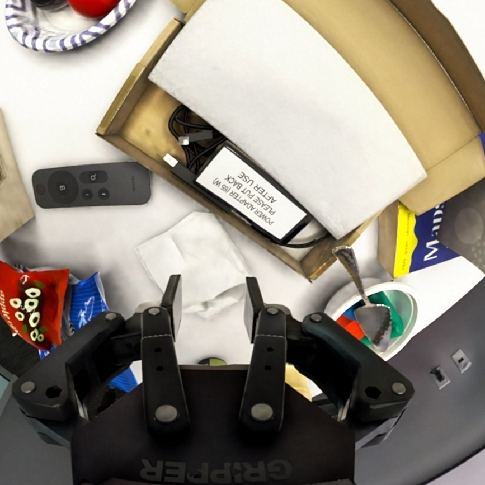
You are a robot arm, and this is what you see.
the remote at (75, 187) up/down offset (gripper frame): Up by 4cm.
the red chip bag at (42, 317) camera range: 29cm.
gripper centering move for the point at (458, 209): Right by 26cm, then up by 4cm.
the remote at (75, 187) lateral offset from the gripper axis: Left by 15cm.
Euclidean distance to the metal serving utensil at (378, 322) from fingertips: 26cm.
